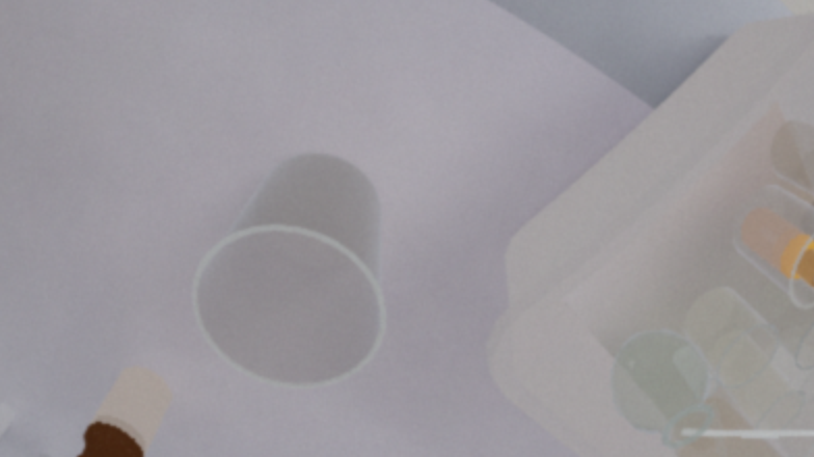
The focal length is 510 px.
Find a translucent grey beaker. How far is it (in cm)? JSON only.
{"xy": [316, 252], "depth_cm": 27.2}
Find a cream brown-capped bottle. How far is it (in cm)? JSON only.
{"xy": [150, 401], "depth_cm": 27.8}
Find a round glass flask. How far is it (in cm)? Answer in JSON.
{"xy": [673, 391], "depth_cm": 22.8}
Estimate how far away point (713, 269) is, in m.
0.277
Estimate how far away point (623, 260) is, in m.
0.273
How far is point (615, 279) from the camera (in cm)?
27.7
